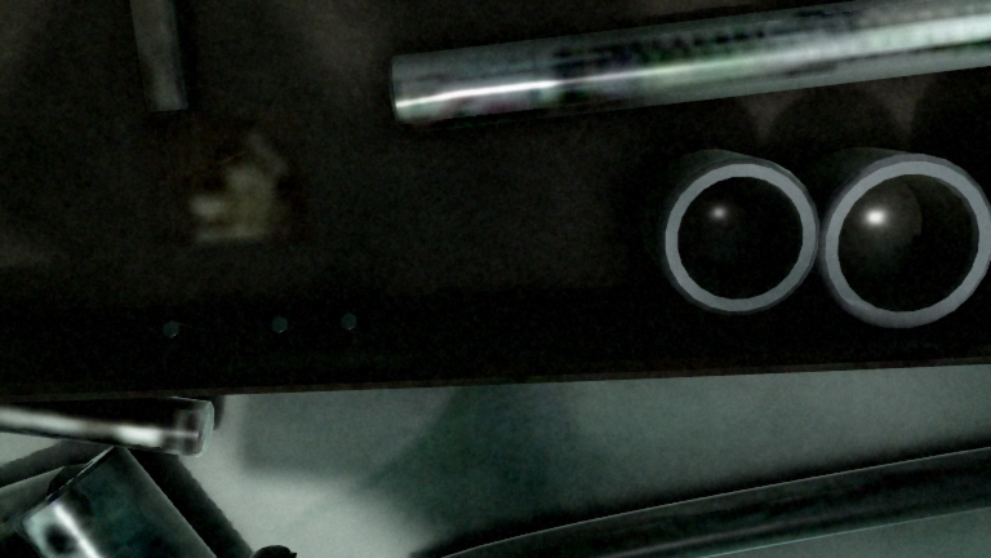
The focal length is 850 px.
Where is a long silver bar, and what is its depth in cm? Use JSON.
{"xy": [420, 96], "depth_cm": 14.6}
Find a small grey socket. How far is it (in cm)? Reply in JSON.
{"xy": [688, 217], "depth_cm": 14.6}
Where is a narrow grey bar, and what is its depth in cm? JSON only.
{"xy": [152, 48], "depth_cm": 15.3}
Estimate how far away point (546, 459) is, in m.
0.176
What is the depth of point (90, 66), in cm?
16.0
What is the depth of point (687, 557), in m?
0.167
